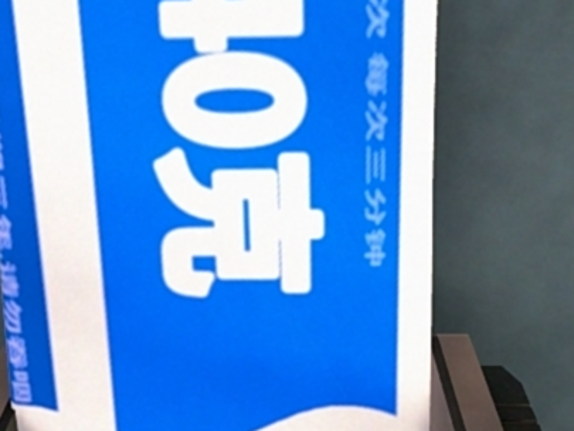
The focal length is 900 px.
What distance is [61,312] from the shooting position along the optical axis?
0.118 metres

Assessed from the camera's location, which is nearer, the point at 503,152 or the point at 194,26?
the point at 194,26

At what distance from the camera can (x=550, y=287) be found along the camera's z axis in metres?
0.176

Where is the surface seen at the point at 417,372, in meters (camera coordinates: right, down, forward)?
(0.018, 0.021, 0.122)

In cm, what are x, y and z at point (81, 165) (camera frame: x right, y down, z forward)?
(-2.5, -0.6, 11.0)

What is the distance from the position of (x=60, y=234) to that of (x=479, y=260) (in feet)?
0.292

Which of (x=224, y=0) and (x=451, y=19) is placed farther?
(x=451, y=19)

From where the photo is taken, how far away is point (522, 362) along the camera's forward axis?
18.3 cm

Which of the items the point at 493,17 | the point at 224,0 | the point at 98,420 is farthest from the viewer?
the point at 493,17

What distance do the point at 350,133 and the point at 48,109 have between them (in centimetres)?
3.6

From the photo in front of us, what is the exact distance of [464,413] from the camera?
12.4cm

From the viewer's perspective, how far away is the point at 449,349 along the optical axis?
13.9 cm

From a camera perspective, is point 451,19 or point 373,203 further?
point 451,19

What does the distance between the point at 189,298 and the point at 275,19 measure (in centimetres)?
3.8

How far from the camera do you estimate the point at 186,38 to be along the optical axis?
104 millimetres

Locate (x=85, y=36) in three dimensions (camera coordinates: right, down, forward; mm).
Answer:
(-23, -21, 104)

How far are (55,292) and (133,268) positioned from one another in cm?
1.1

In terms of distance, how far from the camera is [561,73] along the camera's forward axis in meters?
0.159

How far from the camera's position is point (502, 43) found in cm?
15.7

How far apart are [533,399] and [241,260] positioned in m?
0.097

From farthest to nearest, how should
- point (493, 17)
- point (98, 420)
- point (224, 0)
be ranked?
point (493, 17) → point (98, 420) → point (224, 0)

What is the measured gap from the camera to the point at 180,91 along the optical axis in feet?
0.349
